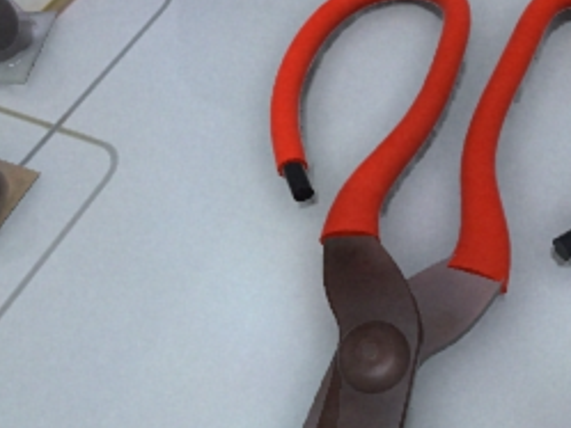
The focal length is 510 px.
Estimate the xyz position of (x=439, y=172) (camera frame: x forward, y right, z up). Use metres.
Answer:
(0.124, 0.039, 0.010)

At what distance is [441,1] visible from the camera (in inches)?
5.66

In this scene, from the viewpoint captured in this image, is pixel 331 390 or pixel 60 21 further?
pixel 60 21

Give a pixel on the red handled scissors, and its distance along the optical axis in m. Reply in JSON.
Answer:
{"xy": [345, 424], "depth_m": 0.092}

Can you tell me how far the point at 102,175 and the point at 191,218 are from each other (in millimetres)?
34

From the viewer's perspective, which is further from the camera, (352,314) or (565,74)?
(565,74)

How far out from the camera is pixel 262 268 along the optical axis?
12.5 centimetres

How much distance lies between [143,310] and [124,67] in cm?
8.8

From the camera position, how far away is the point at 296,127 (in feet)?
0.44

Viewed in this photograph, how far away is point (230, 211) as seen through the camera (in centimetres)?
13.6

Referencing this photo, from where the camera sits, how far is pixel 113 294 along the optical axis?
133mm

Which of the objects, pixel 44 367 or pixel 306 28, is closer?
pixel 44 367

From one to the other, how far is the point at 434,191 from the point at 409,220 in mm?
10

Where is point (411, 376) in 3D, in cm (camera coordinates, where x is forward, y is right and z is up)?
(9.2, 2.4, -3.1)

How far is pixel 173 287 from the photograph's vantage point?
0.13 meters

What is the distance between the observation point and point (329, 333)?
0.365 feet

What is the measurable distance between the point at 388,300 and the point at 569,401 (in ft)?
0.13

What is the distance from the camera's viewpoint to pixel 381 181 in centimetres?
11.8
